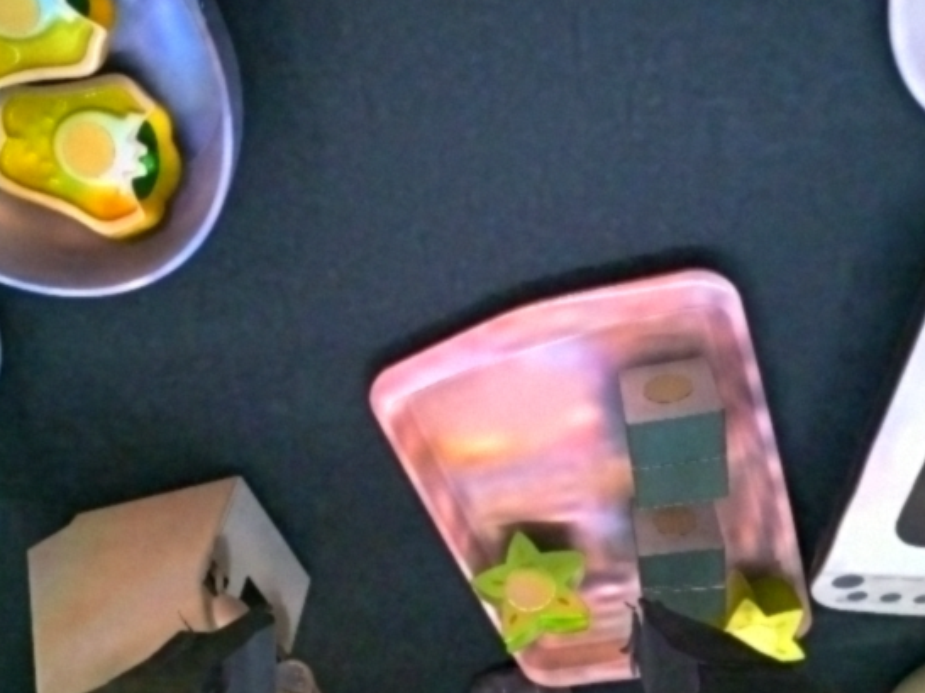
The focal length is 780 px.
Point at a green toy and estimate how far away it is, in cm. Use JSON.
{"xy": [536, 604], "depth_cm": 34.1}
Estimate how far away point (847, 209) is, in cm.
27.2
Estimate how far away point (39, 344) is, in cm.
32.5
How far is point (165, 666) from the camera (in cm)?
10.2
